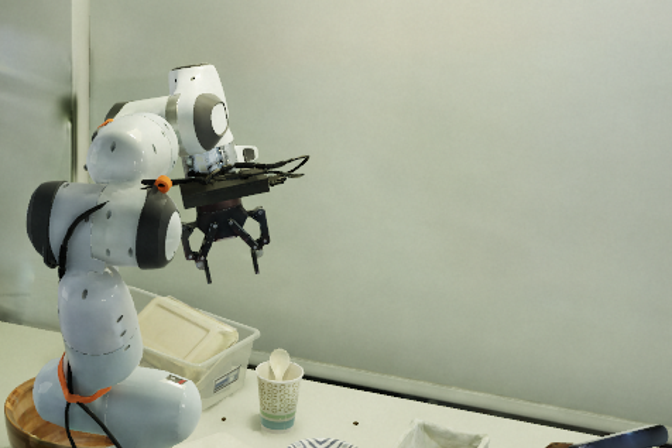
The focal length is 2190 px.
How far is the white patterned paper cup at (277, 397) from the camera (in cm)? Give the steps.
True span ≈ 7.2 cm
Edges: (258, 397), (297, 397)
Span in the image = 297 − 258 = 39 px
Depth = focal length × true span / span in the image = 2190 × 7.2 / 39 = 404.3 cm
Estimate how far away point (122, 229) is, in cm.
299.8
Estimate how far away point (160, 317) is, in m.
4.17
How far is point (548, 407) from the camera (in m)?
4.15
